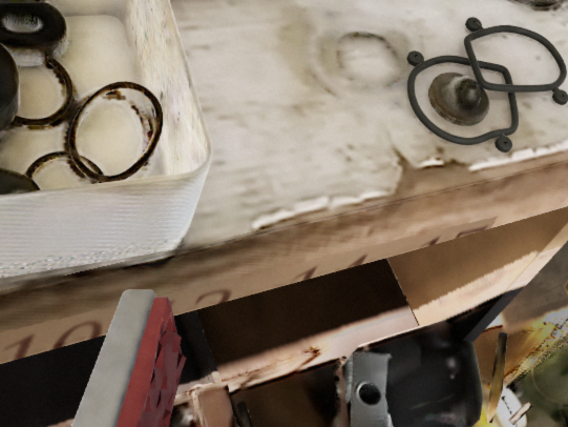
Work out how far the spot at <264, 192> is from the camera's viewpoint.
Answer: ~25.1 cm
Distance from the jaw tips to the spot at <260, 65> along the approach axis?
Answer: ~14.5 cm
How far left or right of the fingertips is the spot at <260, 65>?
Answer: 4.9 cm to the left
